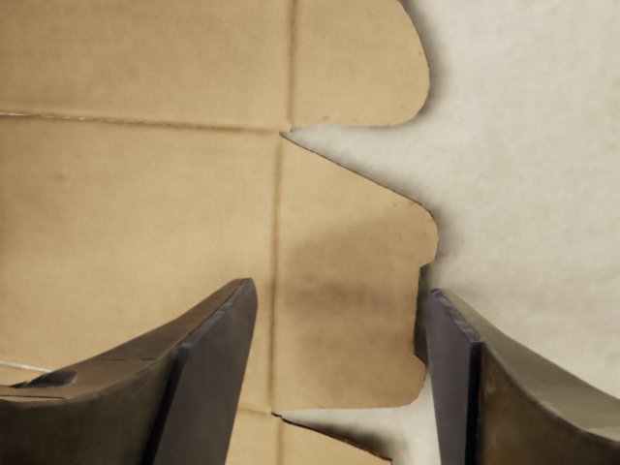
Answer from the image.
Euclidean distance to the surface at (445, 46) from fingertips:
0.07m
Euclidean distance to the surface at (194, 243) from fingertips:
0.05m
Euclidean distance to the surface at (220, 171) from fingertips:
0.05m
